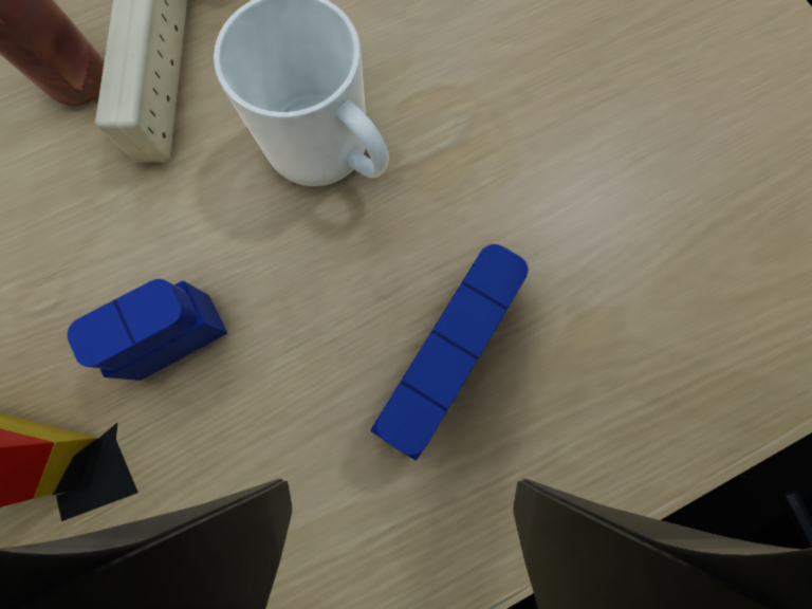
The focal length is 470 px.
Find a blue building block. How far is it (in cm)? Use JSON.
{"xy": [414, 403], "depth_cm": 24.6}
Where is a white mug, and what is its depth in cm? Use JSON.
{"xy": [270, 85], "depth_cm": 31.3}
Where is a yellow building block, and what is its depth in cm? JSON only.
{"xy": [73, 444], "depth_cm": 27.6}
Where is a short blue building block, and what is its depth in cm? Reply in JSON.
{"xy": [148, 328], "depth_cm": 25.4}
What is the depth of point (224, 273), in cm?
32.0
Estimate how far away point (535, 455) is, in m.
0.296
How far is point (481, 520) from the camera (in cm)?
28.8
